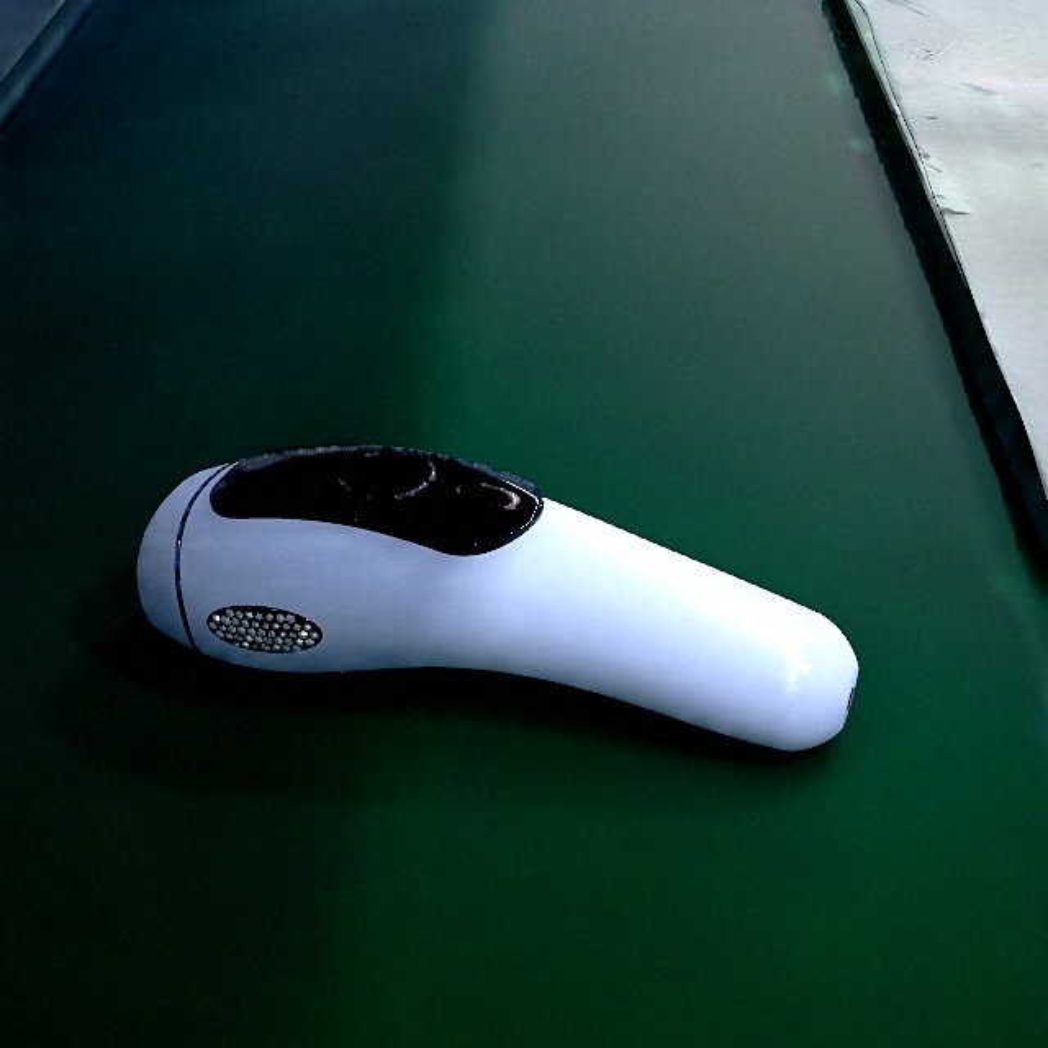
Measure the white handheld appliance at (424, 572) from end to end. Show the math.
Physical size: about 18.8 cm
Endpoints: (146, 529), (844, 638)
Apparent size = sqrt((844 - 146)^2 + (638 - 529)^2) = 706 px
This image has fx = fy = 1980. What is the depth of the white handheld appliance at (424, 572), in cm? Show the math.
Distance from the camera = focal length * physical size / apparent size = 1980 * 18.8 / 706 = 52.7 cm
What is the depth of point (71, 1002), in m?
0.442
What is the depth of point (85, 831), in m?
0.494
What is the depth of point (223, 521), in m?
0.525
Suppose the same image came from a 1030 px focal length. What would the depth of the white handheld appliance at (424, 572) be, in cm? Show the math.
Distance from the camera = focal length * physical size / apparent size = 1030 * 18.8 / 706 = 27.4 cm
